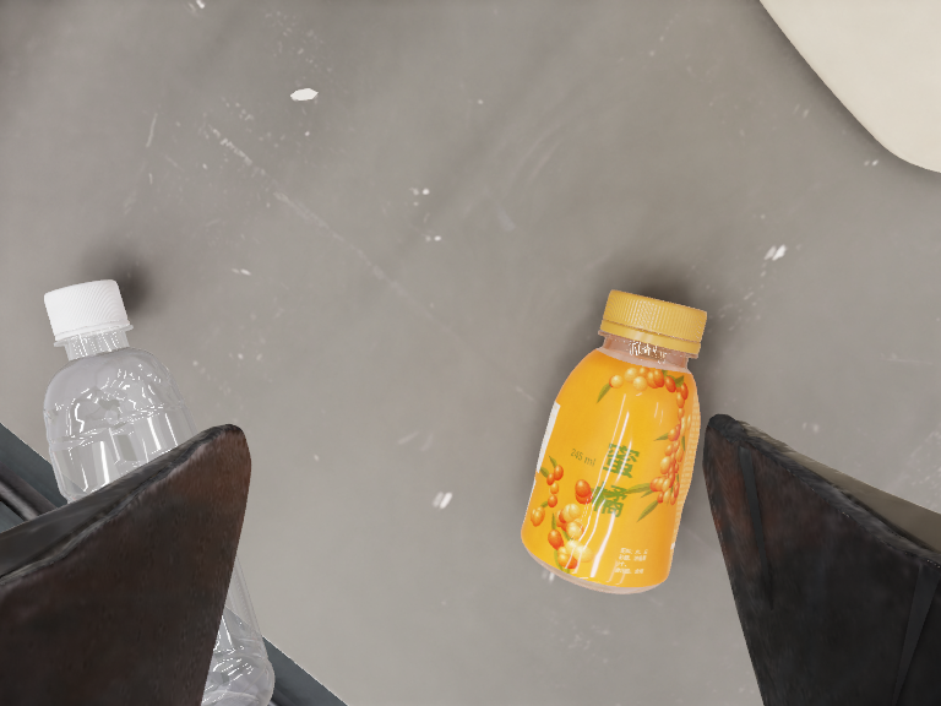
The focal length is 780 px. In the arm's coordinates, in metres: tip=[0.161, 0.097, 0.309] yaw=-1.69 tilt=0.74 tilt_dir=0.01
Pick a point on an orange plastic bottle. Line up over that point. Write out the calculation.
Orange plastic bottle: pixel (583, 525)
Spot straight below the gripper: (531, 301)
Error right in the picture ≈ 0.022 m
Error up in the picture ≈ -0.080 m
Picture right, in the arm's axes = (cos(yaw), sin(yaw)) = (cos(-1.69), sin(-1.69)) = (-0.119, -0.993)
Picture up, in the arm's axes = (-sin(yaw), cos(yaw)) = (0.993, -0.119)
Move = error right × picture right + error up × picture up = 0.022 × (-0.119, -0.993) + (-0.080) × (0.993, -0.119) = (-0.082, -0.012) m
New position = tip + move = (0.161, 0.097) + (-0.082, -0.012) = (0.079, 0.085) m
Length of the move = √((-0.082)² + (-0.012)²) = 0.083 m
Lined up to begin with (within 0.02 m)? 0.083 ≥ 0.02, so no
